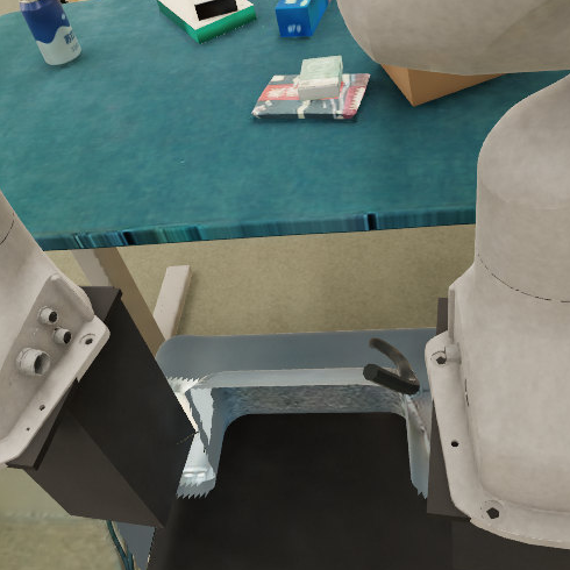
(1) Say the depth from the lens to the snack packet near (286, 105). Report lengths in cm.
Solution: About 84.8 cm.
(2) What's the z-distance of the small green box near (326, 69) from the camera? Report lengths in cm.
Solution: Depth: 85.4 cm.
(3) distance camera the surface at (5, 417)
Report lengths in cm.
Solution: It's 56.6 cm away.
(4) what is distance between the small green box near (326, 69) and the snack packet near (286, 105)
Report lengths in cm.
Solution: Best guess: 7.4 cm.
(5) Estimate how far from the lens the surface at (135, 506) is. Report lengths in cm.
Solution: The surface at (135, 506) sits about 79.5 cm away.
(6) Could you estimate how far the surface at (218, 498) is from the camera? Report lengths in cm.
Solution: It's 110.8 cm away.
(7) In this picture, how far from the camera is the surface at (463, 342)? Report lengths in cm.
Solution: Approximately 47.1 cm.
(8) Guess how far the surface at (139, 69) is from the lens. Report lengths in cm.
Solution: Maybe 103.0 cm.
